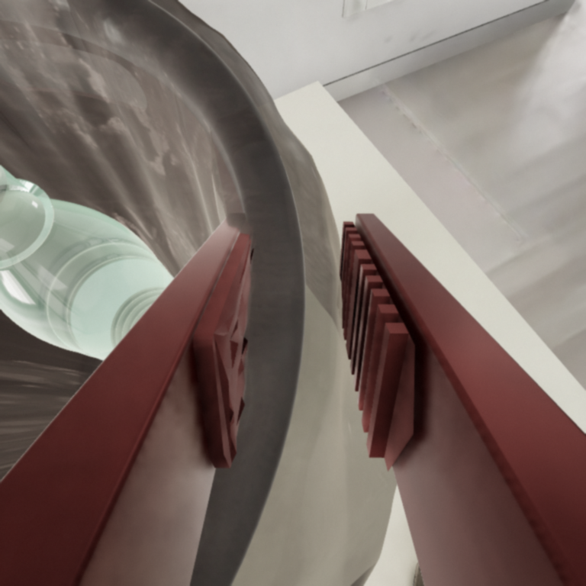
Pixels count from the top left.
Which sits in front relative to the camera, pixel column 413, row 45 or pixel column 418, row 240?
Pixel column 418, row 240

What's the z-distance of pixel column 329, row 83 from the camera in m? No need to be exact.
Roughly 1.3 m

what's the real distance pixel column 413, row 45 to pixel column 484, row 204
Report lengths in m. No need to be exact.
Roughly 0.7 m

Which sits in front relative to the camera, pixel column 346, row 235 or pixel column 458, row 77?
Pixel column 346, row 235

Camera distance of pixel column 484, row 204 in m? No need to be exact.
Roughly 1.3 m

depth from camera for pixel column 224, row 33
Report lengths in m. No need to be exact.
Roughly 1.0 m

